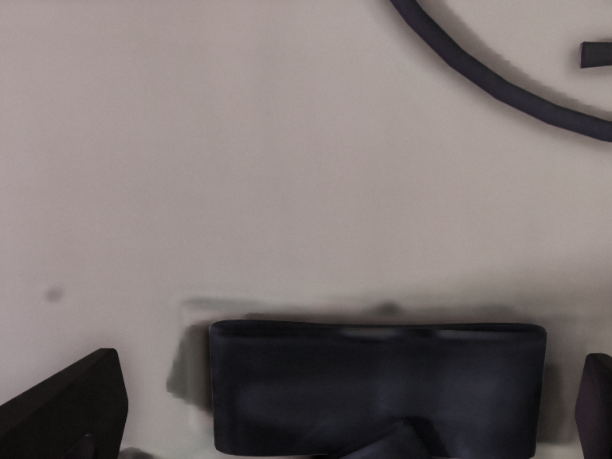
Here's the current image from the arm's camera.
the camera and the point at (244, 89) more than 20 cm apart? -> no
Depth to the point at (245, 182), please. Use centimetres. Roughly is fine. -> 11 cm or so.
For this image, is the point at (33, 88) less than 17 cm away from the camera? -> yes
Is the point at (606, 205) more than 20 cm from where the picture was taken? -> no
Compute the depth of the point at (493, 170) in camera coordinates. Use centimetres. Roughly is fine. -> I'd estimate 11 cm.
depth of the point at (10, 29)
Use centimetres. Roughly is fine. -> About 11 cm.
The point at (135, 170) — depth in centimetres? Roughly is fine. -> The camera is 11 cm from the point at (135, 170).
